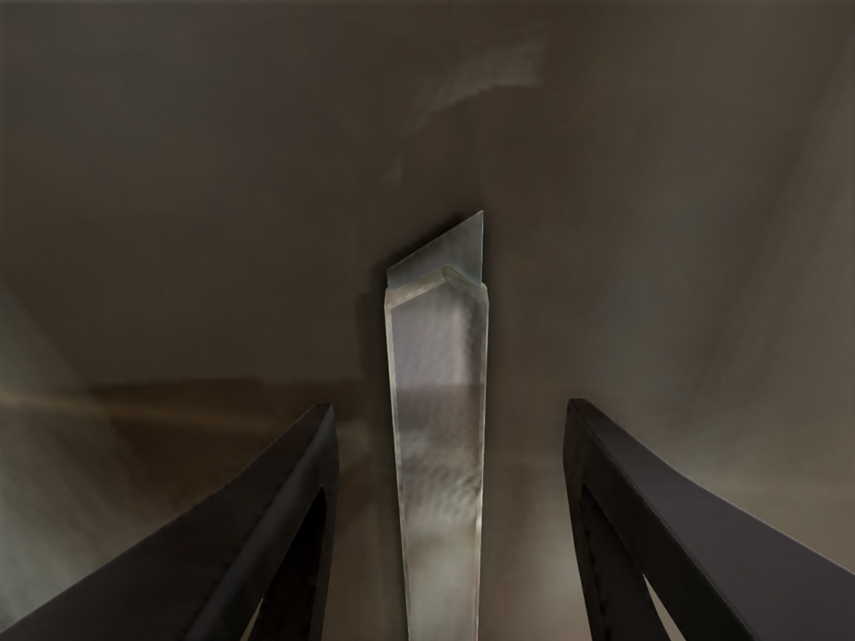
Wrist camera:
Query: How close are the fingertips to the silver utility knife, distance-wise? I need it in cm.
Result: 3.1 cm
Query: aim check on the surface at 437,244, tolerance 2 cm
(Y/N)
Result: N
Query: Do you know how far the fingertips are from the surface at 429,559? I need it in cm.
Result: 5.3 cm
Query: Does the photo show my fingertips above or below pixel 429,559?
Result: Above
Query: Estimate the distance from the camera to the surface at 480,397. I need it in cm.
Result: 12.8 cm
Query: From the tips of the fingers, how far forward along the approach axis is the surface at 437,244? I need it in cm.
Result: 1.2 cm
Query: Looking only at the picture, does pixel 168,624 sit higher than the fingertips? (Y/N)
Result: N
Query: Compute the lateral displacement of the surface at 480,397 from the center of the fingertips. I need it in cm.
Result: Right by 0.6 cm
